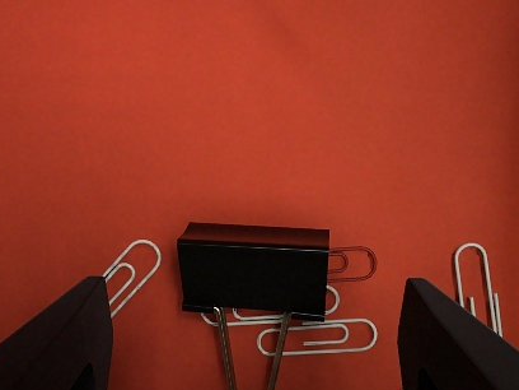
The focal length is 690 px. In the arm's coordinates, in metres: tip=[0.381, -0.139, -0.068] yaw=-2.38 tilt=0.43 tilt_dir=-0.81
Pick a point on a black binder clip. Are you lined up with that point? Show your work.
Black binder clip: pixel (300, 273)
Where the gripper would land: (254, 267)
Gap right in the picture ≈ 0.010 m
Gap up in the picture ≈ -0.001 m
Picture right, in the arm's axes = (cos(yaw), sin(yaw)) = (cos(-2.38), sin(-2.38)) = (-0.724, -0.690)
Picture up, in the arm's axes = (-sin(yaw), cos(yaw)) = (0.690, -0.724)
Move = gap right × picture right + gap up × picture up = 0.010 × (-0.724, -0.690) + (-0.001) × (0.690, -0.724) = (-0.008, -0.006) m
New position = tip + move = (0.381, -0.139) + (-0.008, -0.006) = (0.373, -0.145) m
Distance to move = √((-0.008)² + (-0.006)²) = 0.010 m
Lined up (within 0.02 m)? 0.010 < 0.02, so yes
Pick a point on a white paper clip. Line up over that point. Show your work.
White paper clip: pixel (297, 328)
Where the gripper would land: (254, 267)
Gap right in the picture ≈ 0.010 m
Gap up in the picture ≈ -0.017 m
Picture right, in the arm's axes = (cos(yaw), sin(yaw)) = (cos(-2.38), sin(-2.38)) = (-0.724, -0.690)
Picture up, in the arm's axes = (-sin(yaw), cos(yaw)) = (0.690, -0.724)
Move = gap right × picture right + gap up × picture up = 0.010 × (-0.724, -0.690) + (-0.017) × (0.690, -0.724) = (-0.019, 0.005) m
New position = tip + move = (0.381, -0.139) + (-0.019, 0.005) = (0.362, -0.134) m
Distance to move = √((-0.019)² + 0.005²) = 0.01965 m
Lined up to begin with (within 0.02 m)? 0.01965 < 0.02, so yes
